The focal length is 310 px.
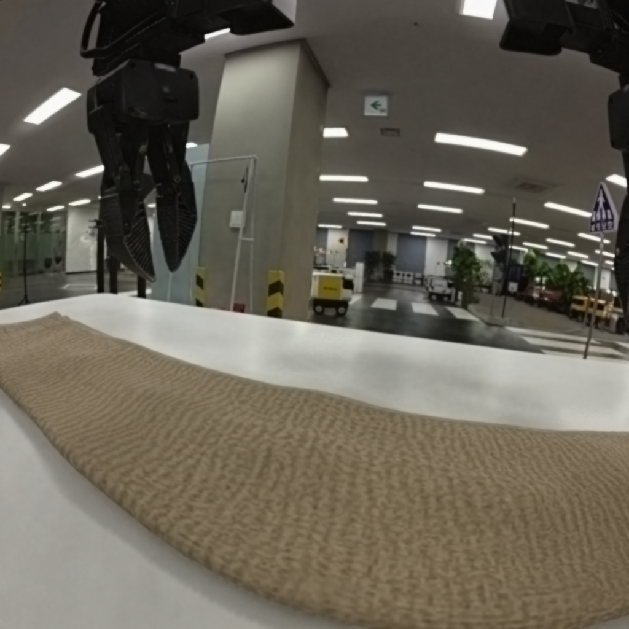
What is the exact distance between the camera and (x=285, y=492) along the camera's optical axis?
121mm

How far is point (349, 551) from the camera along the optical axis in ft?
0.300

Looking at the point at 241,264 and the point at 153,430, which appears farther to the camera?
the point at 241,264

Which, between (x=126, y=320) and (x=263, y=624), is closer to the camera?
(x=263, y=624)

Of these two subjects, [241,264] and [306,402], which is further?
[241,264]

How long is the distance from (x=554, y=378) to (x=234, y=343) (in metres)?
0.401

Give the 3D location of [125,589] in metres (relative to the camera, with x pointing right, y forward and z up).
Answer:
(-0.066, 0.064, -0.096)

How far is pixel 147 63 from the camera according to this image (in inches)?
5.74

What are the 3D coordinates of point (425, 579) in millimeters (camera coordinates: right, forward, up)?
(39, 76, -92)

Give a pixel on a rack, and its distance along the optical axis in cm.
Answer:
[252, 240], 195.5 cm

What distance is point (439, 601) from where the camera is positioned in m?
0.065

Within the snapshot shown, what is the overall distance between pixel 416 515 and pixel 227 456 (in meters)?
0.092

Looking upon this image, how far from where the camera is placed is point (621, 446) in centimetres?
12.8

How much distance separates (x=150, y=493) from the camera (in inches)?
3.97

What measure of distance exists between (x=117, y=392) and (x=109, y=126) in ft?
0.610

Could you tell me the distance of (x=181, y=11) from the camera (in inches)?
4.84

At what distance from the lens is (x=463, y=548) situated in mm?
88

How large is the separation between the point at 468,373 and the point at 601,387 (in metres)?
0.194
